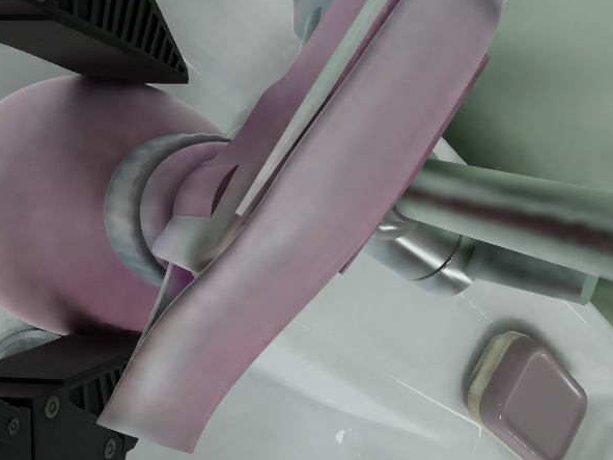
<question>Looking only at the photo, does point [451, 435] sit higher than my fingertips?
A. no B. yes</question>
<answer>A. no</answer>
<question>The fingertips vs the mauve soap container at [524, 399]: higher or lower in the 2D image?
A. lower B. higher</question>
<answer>B. higher</answer>
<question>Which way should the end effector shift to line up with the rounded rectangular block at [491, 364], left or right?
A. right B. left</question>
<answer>A. right</answer>
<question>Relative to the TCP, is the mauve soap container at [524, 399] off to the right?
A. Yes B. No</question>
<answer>A. Yes</answer>
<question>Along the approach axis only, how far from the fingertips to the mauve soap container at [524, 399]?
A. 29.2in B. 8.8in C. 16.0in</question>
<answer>B. 8.8in</answer>
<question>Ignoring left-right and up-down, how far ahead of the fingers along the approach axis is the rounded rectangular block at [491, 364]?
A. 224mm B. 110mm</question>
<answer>A. 224mm</answer>
